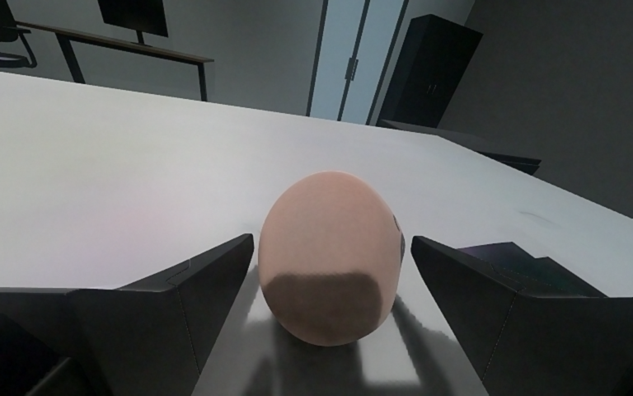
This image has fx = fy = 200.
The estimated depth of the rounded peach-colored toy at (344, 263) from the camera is 0.074 m.
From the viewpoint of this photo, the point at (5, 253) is 0.117 m away.
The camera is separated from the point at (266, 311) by 0.118 m.
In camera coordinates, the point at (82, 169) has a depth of 0.195 m.
